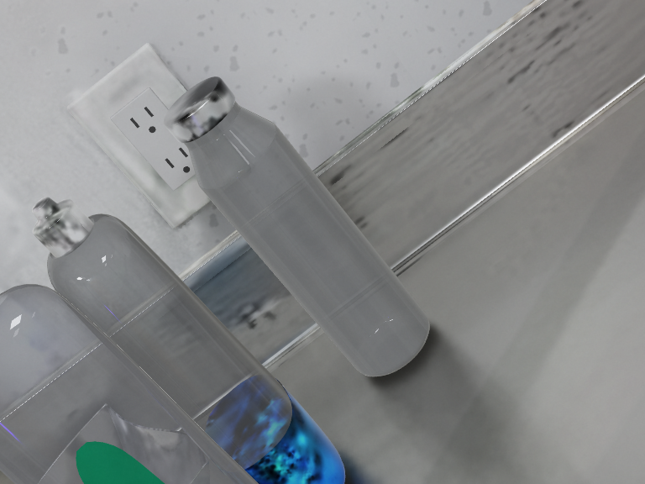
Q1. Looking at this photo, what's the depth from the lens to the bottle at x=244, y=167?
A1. 70.0 cm

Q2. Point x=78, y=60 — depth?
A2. 78.2 cm

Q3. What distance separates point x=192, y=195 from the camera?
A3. 82.9 cm

